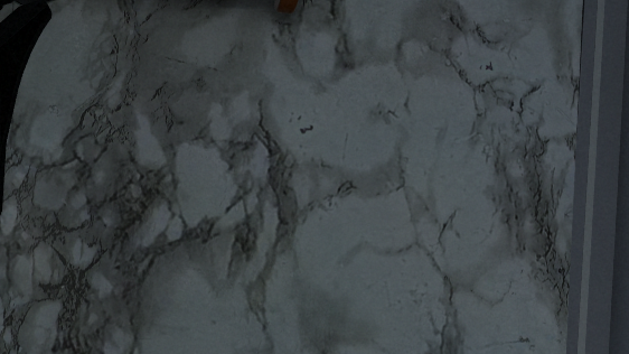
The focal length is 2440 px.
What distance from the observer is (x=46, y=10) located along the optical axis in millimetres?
1277

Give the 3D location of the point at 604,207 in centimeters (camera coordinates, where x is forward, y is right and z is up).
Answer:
(160.1, 19.0, -2.0)

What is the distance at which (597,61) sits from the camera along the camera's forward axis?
1643 millimetres

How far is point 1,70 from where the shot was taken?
49.67 inches

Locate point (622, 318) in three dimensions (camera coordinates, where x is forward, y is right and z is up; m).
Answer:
(1.538, 0.194, -0.089)

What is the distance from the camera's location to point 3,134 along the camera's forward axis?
125.0 cm

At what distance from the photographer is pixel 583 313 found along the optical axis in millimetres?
1566

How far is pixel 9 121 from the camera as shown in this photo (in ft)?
4.109

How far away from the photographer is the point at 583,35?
1651 mm

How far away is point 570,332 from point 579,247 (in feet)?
0.197

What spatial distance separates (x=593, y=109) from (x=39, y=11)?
48.8cm

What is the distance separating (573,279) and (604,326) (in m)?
0.036

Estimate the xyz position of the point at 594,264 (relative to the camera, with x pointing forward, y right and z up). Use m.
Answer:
(1.583, 0.181, -0.057)

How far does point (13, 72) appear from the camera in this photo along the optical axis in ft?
4.127

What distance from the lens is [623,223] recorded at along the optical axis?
1576mm
